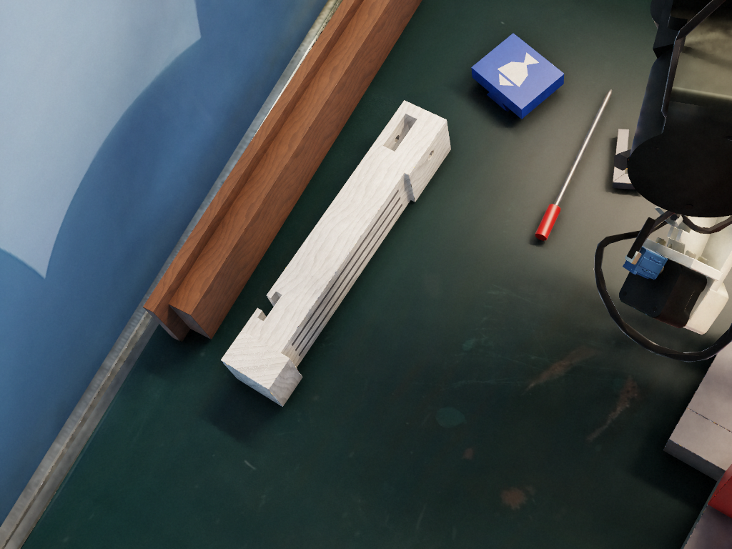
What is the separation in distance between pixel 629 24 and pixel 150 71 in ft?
1.238

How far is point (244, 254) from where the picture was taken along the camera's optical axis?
0.713 m

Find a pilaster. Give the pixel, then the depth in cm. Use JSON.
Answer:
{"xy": [376, 184], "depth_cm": 70.5}

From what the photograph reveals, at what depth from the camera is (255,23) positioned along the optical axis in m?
0.814

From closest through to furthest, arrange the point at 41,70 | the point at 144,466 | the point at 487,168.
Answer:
1. the point at 41,70
2. the point at 144,466
3. the point at 487,168

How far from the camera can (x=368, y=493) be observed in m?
0.658

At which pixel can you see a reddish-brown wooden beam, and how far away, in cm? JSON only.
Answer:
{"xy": [229, 265], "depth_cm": 69.9}

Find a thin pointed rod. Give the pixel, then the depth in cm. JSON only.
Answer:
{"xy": [555, 209], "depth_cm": 71.1}

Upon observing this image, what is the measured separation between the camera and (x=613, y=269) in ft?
2.280

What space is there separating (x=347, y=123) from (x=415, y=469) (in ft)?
0.936

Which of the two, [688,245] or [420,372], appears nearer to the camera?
[688,245]

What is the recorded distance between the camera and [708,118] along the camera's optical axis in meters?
0.395

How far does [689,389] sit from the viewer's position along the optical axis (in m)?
0.652

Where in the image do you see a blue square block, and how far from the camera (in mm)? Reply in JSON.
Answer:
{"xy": [536, 78], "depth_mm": 744}

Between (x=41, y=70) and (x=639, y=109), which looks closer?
(x=41, y=70)

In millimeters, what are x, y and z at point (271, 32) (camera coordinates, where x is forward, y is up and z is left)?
(844, 210, 82)

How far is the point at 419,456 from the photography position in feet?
2.174

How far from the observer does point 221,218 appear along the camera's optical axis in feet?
2.305

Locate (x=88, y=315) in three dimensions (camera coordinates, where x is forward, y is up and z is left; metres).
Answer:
(0.754, -0.032, 0.215)

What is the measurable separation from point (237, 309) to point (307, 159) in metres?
0.126

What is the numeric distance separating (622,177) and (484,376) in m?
0.180
